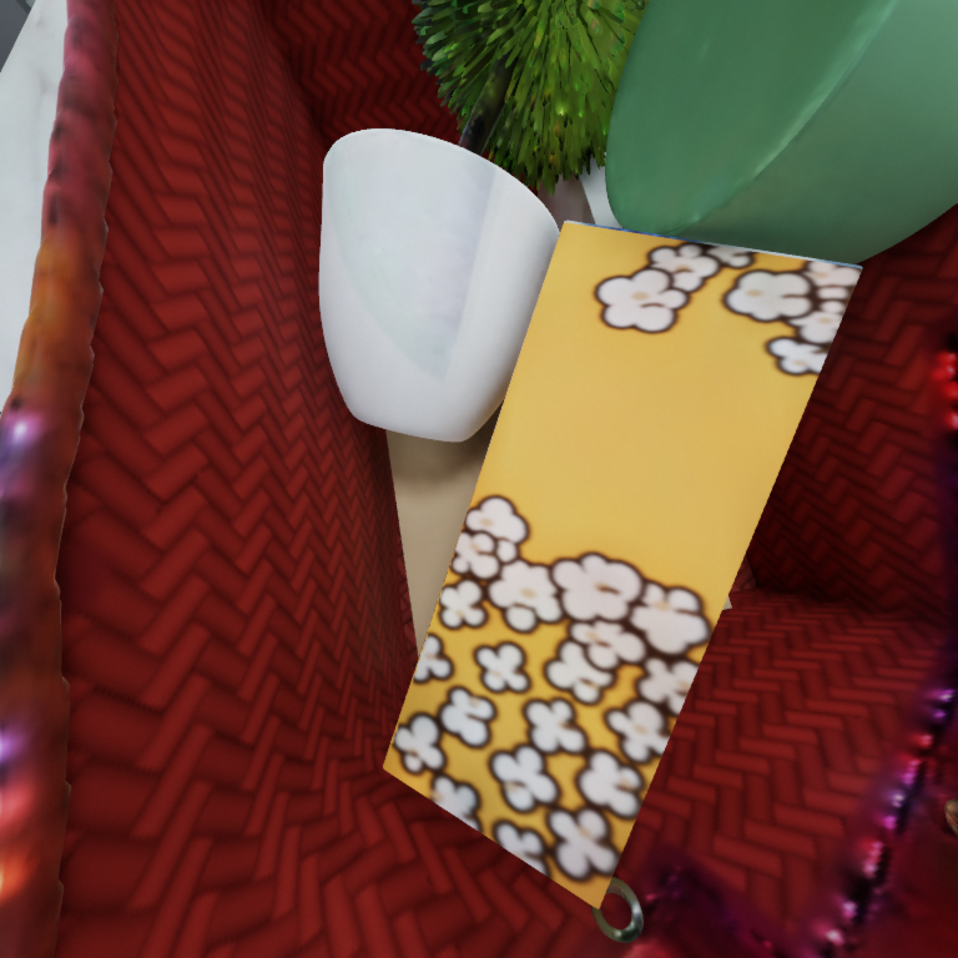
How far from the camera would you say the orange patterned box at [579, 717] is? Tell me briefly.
73 millimeters from the camera.

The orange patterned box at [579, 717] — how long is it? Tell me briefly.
It's about 165 millimeters long.

